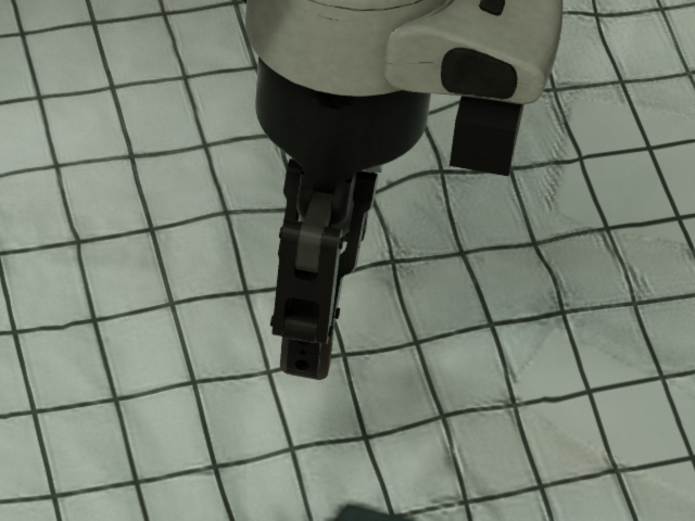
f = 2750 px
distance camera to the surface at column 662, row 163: 1.43 meters
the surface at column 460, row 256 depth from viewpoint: 1.38 meters
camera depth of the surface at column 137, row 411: 1.31 meters
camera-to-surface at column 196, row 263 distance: 1.36 meters
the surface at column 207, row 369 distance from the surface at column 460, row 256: 0.15 meters
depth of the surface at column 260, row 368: 1.33 meters
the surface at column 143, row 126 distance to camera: 1.41 meters
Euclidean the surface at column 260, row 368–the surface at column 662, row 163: 0.25 meters
